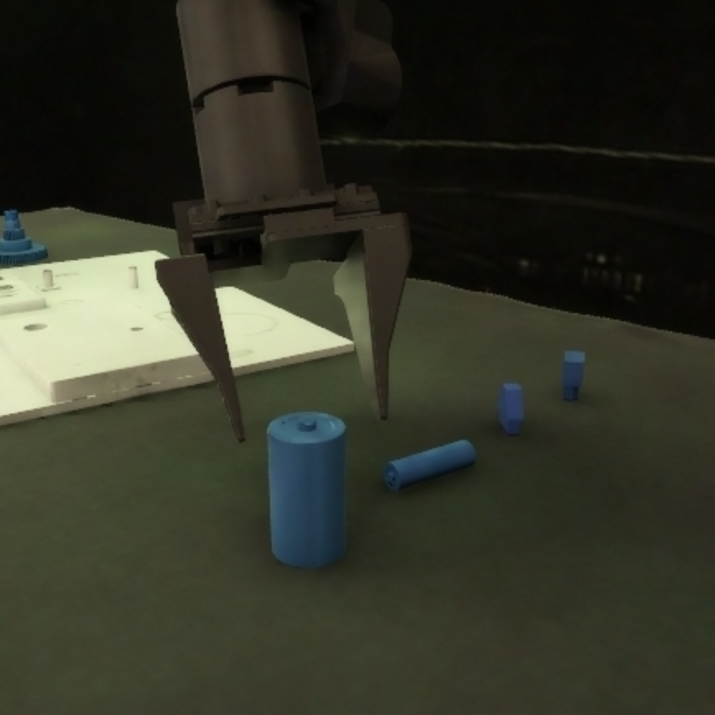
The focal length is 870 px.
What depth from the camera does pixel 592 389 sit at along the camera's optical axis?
56.6 centimetres

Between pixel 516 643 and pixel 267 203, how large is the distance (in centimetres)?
19.8

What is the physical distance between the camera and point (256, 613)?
1.100 ft

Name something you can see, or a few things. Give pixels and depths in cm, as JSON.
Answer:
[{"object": "large blue gear", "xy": [35, 254], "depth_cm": 91.0}, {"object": "large blue cylinder", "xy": [300, 462], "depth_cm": 34.9}, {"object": "thin blue cylinder", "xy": [417, 468], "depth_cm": 43.0}, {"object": "blue block", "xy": [574, 384], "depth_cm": 53.9}]

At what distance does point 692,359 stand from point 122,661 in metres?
0.46

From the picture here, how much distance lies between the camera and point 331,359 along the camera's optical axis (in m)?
0.62

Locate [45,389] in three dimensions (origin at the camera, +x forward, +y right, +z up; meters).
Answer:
(0.530, -0.191, -0.020)

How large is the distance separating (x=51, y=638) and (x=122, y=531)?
0.256 feet

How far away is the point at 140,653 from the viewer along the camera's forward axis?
312mm

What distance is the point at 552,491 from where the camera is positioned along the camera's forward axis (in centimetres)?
43.2

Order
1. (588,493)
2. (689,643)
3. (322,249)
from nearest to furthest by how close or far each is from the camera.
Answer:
(689,643) < (322,249) < (588,493)

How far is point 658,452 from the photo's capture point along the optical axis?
18.77 inches

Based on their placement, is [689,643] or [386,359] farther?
[386,359]

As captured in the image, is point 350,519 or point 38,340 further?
point 38,340

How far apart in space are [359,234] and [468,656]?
0.18 meters

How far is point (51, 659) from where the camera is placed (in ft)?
1.01

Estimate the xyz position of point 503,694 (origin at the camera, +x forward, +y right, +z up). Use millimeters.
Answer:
(294, 49, -114)

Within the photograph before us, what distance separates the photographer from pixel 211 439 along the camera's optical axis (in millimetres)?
490
